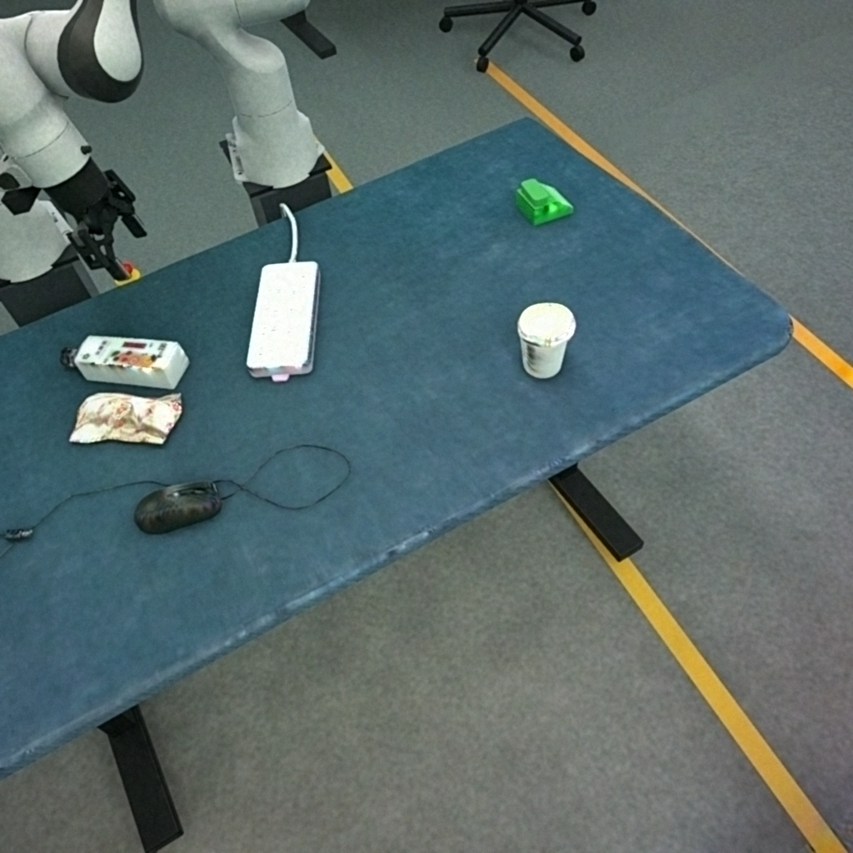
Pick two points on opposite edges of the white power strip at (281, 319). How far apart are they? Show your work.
Actual span ≈ 10.3 cm
Opposite edges: (255, 315), (315, 325)
Apparent span = √((315 - 255)² + (325 - 315)²) = 61 px
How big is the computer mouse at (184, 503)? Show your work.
Actual span ≈ 11.8 cm
Opposite edges: (133, 520), (219, 493)
Apparent span = √((219 - 133)² + (520 - 493)²) = 90 px
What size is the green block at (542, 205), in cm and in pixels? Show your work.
Actual span ≈ 8.4 cm
Opposite edges: (521, 184), (555, 218)
Apparent span = √((555 - 521)² + (218 - 184)²) = 48 px
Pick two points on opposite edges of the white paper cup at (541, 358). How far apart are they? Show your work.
Actual span ≈ 5.7 cm
Opposite edges: (523, 357), (562, 360)
Apparent span = √((562 - 523)² + (360 - 357)²) = 39 px
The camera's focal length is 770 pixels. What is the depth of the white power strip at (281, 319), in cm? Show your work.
Depth = focal length · actual span / apparent span = 770 · 10.3 / 61 = 130.0 cm
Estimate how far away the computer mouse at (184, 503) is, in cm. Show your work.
Depth = focal length · actual span / apparent span = 770 · 11.8 / 90 = 101.0 cm
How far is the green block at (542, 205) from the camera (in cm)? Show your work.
Depth = focal length · actual span / apparent span = 770 · 8.4 / 48 = 134.8 cm
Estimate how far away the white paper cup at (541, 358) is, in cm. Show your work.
Depth = focal length · actual span / apparent span = 770 · 5.7 / 39 = 112.5 cm
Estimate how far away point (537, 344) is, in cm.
107.3
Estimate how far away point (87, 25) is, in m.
0.870
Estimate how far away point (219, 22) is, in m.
1.242
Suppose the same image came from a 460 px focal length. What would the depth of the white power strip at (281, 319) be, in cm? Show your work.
Depth = focal length · actual span / apparent span = 460 · 10.3 / 61 = 77.7 cm
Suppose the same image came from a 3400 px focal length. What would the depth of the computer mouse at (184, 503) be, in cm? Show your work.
Depth = focal length · actual span / apparent span = 3400 · 11.8 / 90 = 445.8 cm
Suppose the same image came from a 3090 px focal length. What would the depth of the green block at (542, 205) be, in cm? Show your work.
Depth = focal length · actual span / apparent span = 3090 · 8.4 / 48 = 540.8 cm
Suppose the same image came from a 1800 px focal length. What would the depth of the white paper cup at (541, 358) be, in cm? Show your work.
Depth = focal length · actual span / apparent span = 1800 · 5.7 / 39 = 263.1 cm
